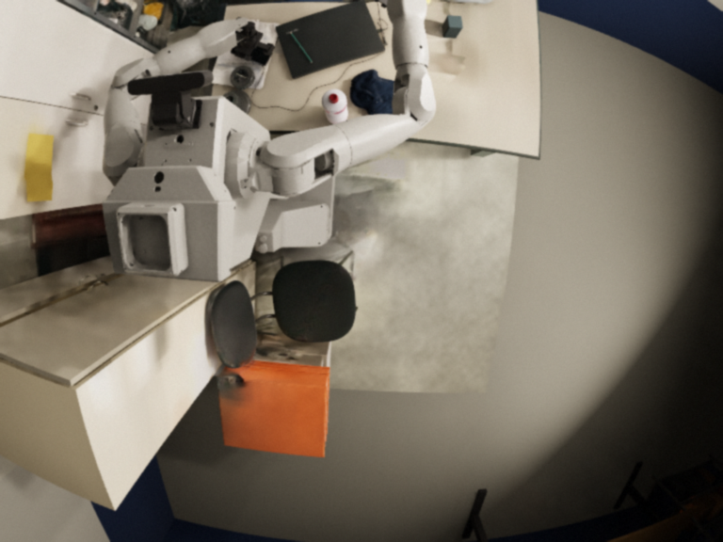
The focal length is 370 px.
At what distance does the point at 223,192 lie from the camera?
2.171ft

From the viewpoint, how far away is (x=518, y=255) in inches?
85.95

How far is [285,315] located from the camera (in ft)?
5.876

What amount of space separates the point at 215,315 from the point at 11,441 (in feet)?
3.019

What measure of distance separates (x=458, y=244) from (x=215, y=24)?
1743mm

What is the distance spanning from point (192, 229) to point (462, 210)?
5.860 feet

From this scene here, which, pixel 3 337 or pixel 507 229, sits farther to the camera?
pixel 507 229

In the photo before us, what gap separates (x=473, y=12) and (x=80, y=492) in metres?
2.194

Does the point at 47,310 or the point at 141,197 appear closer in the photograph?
the point at 141,197

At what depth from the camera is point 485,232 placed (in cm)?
215.4

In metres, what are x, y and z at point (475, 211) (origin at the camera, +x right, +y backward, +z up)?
(0.692, -2.129, 0.362)

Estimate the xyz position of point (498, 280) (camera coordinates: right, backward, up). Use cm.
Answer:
(86.6, -221.2, -6.3)

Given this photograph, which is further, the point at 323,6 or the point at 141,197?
the point at 323,6

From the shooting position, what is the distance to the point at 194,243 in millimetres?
632

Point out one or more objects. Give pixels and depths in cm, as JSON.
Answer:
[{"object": "black laptop", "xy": [342, 32], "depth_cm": 124.0}, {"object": "white cleaner bottle", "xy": [331, 110], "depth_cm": 112.2}, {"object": "black chair", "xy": [322, 295], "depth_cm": 176.6}, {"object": "orange box", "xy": [276, 403], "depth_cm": 152.8}, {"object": "beige furniture", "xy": [56, 330], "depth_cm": 78.4}]

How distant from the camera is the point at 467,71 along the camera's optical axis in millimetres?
1294

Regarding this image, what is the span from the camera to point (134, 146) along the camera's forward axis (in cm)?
74.4

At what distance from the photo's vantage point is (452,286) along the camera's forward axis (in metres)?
2.214
